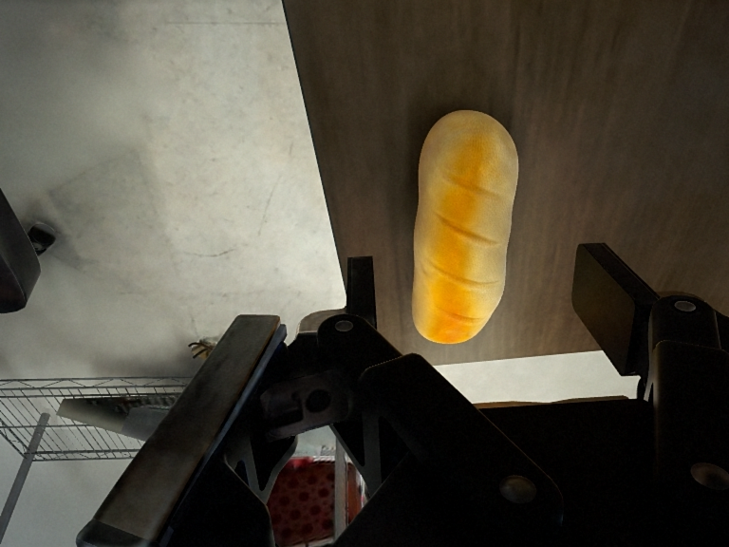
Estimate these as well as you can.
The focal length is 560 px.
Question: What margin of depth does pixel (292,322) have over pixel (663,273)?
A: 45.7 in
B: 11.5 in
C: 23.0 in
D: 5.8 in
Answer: A

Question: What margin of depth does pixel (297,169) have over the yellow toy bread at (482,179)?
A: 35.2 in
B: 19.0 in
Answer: A

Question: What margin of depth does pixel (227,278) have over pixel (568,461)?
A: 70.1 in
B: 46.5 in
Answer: B

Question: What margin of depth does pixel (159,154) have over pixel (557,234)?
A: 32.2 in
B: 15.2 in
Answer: A

